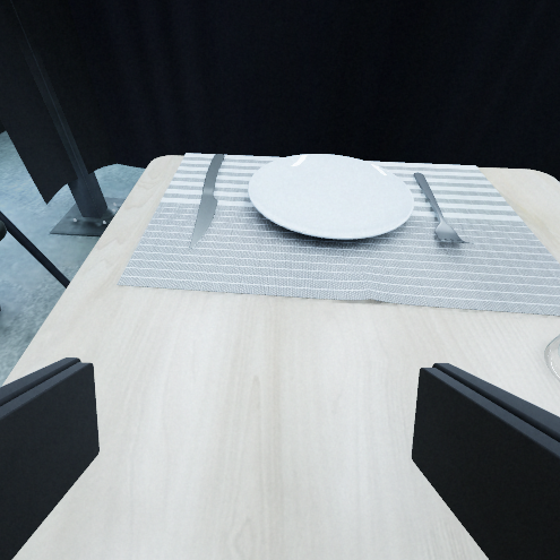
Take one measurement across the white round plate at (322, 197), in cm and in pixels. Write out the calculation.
Physical size ≈ 20.1 cm
Opposite edges: (247, 190), (413, 202)
Apparent size = √((413 − 247)² + (202 − 190)²) = 166 px
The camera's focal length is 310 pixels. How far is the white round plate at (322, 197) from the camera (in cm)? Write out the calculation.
Distance from the camera = focal length × physical size / apparent size = 310 × 20.1 / 166 = 37.5 cm
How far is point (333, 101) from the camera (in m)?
1.11
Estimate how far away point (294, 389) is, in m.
0.23
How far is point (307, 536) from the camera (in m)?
0.18
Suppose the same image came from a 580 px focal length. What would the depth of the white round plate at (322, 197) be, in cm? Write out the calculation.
Distance from the camera = focal length × physical size / apparent size = 580 × 20.1 / 166 = 70.2 cm
